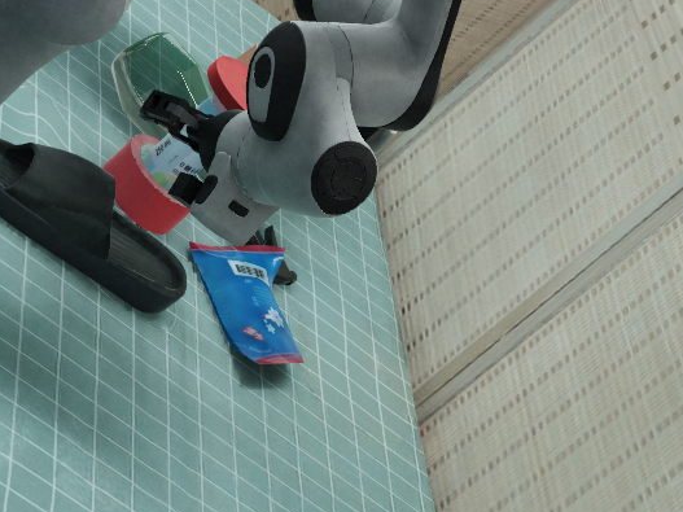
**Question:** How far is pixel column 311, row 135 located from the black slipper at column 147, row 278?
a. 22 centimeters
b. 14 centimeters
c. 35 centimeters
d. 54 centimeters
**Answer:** c.

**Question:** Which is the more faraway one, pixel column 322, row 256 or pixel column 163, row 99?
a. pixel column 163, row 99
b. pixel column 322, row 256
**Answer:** b.

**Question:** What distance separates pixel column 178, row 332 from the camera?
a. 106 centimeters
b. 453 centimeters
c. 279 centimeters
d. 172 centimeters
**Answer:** c.

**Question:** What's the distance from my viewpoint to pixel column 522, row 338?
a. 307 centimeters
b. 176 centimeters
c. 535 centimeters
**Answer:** a.

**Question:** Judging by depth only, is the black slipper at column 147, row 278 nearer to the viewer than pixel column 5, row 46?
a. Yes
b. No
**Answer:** b.

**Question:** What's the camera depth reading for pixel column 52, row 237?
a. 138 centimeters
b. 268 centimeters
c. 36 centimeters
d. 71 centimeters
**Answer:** b.

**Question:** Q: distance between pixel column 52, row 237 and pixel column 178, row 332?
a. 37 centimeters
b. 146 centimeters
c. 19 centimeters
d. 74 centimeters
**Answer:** c.

